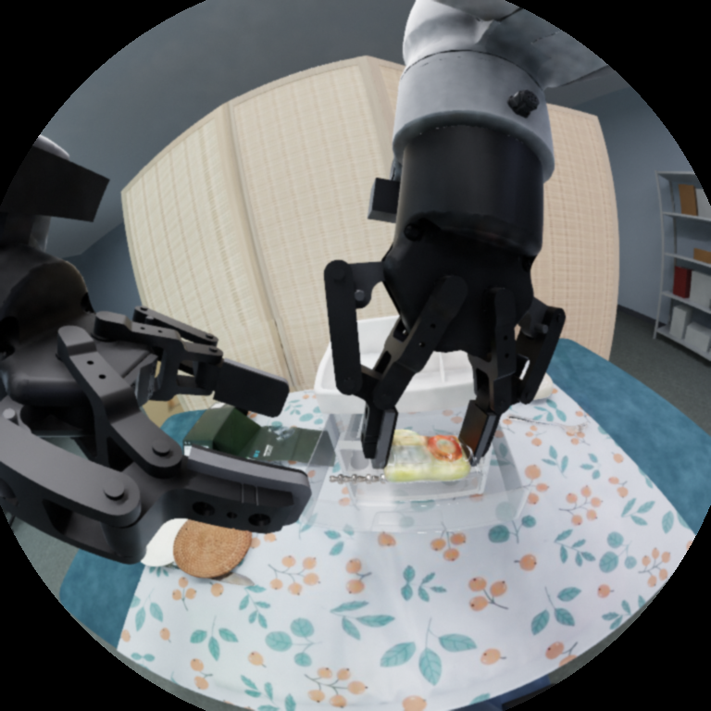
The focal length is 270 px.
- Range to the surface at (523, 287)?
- 11.3 cm.
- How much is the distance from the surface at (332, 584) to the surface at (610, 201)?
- ~166.7 cm
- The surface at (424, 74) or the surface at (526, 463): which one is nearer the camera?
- That's the surface at (424, 74).
